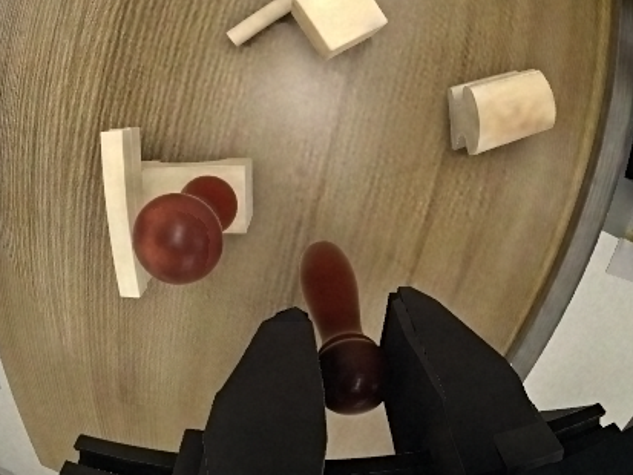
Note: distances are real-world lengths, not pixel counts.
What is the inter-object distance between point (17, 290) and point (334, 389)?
24.2 cm

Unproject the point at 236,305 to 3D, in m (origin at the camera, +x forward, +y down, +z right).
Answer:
(0.190, 0.039, -0.045)

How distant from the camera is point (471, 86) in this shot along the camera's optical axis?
13.7 centimetres

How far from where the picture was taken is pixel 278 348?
2.42 inches

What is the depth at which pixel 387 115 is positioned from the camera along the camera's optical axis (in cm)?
16.2

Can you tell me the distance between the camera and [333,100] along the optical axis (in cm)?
15.8

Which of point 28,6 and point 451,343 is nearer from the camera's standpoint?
point 451,343

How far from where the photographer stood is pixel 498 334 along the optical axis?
21.5 centimetres

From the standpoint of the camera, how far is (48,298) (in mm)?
180

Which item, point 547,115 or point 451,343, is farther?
point 547,115

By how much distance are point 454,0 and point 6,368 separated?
42.5 centimetres

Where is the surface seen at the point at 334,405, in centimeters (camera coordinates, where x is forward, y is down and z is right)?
(6.4, 3.4, 0.4)

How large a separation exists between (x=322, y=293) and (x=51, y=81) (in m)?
0.185

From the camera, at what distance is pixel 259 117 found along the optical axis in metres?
0.158

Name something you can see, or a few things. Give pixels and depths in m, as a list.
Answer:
- wooden block (520, 111): 0.135 m
- wooden cube (348, 16): 0.120 m
- small wooden rod (249, 26): 0.135 m

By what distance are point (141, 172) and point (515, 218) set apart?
0.204 metres

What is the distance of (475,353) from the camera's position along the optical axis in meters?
0.055
